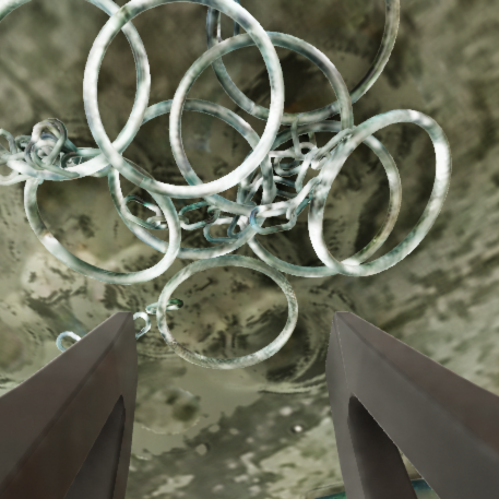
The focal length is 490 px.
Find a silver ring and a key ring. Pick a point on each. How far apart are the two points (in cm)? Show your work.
Silver ring: pixel (249, 359), depth ≈ 10.0 cm
Key ring: pixel (381, 263), depth ≈ 8.2 cm
Gap in the image plane ≈ 2.8 cm
Depth gap = 10.0 − 8.2 = 1.8 cm
Total distance = √(gap in the image plane² + depth gap²) = √(2.8² + 1.8²) = 3.3 cm
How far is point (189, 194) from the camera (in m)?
0.07
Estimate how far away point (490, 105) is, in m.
0.08
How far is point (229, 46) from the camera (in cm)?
6.6
